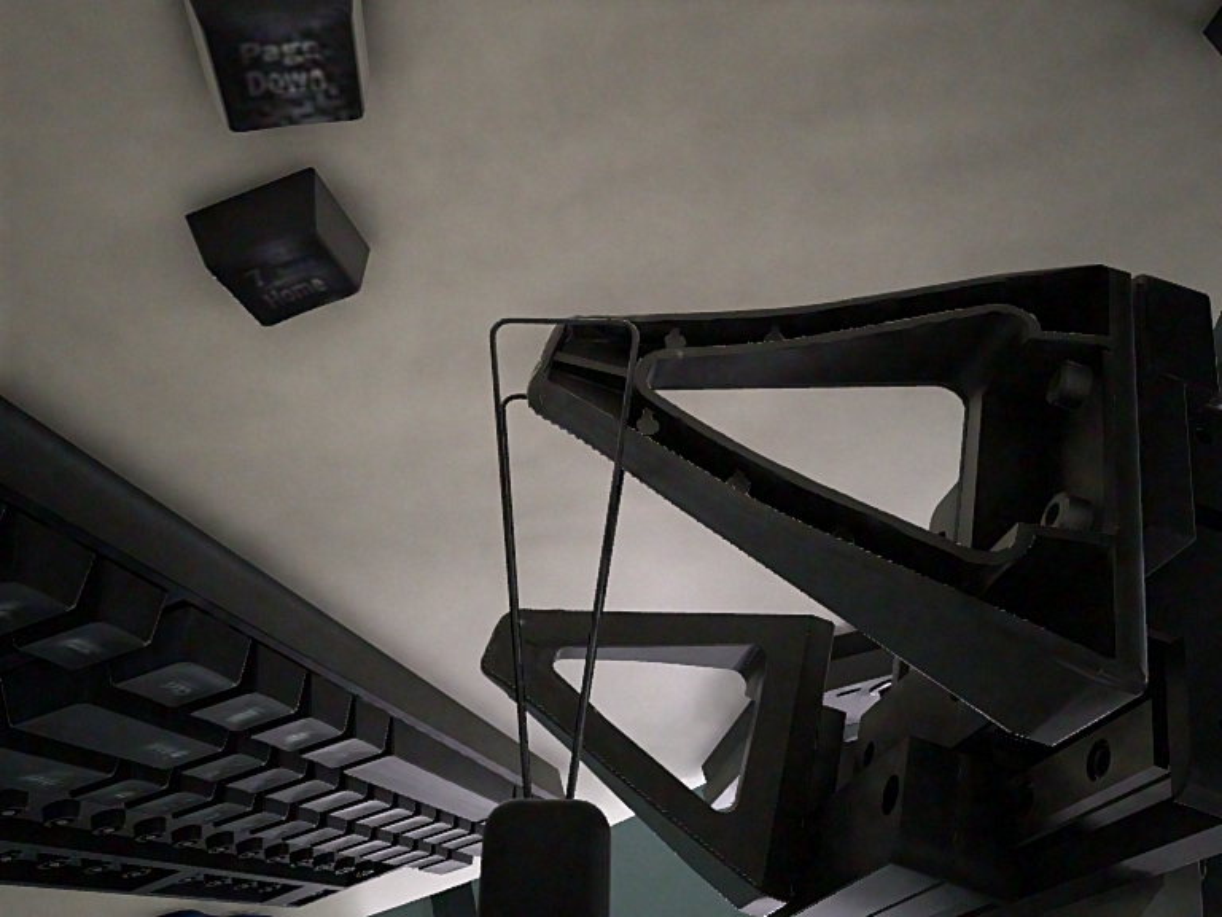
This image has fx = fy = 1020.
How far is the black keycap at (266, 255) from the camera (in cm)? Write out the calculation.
True size: about 1.9 cm
Endpoints: (213, 276), (352, 223)
Size in pixels = sqrt((352 - 213)^2 + (276 - 223)^2) = 149 px
Depth = focal length * true size / size in pixels = 1020 * 1.9 / 149 = 13.0 cm
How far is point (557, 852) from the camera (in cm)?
9.8
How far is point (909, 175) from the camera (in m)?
0.159
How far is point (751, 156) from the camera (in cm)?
14.5
